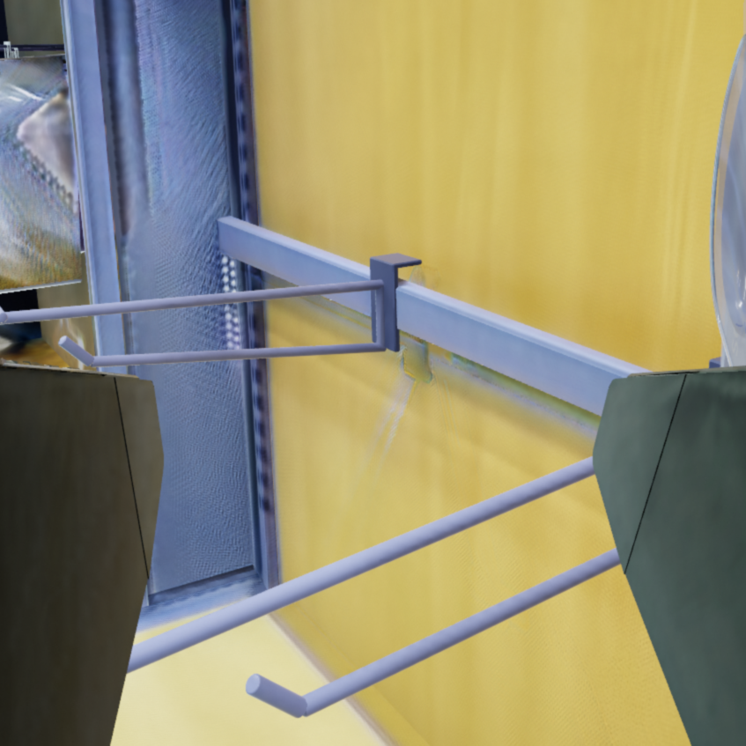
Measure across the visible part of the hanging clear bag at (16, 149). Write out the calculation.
Real size ~ 20.4 cm
Endpoints: (12, 58), (23, 290)
Apparent size = sqrt((23 - 12)**2 + (290 - 58)**2) = 232 px
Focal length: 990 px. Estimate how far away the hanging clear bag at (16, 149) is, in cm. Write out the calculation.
Distance from the camera = focal length * real size / apparent size = 990 * 20.4 / 232 = 87.1 cm
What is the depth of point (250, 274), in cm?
85.6
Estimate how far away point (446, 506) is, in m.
0.643
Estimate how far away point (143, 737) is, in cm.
73.4
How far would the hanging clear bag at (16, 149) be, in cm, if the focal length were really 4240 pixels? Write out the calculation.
Distance from the camera = focal length * real size / apparent size = 4240 * 20.4 / 232 = 372.8 cm
